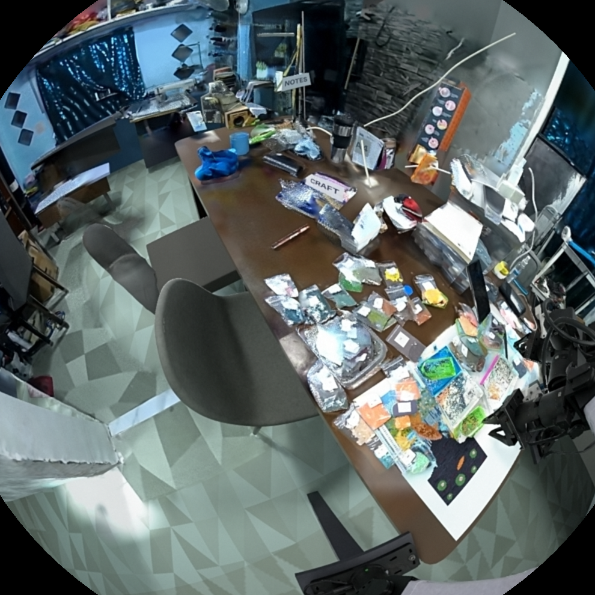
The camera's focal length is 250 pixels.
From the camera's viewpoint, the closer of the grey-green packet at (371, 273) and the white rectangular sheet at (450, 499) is the white rectangular sheet.
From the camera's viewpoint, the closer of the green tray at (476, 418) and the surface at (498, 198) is the green tray at (476, 418).
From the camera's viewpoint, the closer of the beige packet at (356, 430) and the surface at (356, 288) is the beige packet at (356, 430).
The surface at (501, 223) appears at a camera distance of 0.481 m.
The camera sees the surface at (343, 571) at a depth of 0.233 m.
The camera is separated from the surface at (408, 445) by 0.383 m.
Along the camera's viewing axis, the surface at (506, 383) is 0.442 m out.
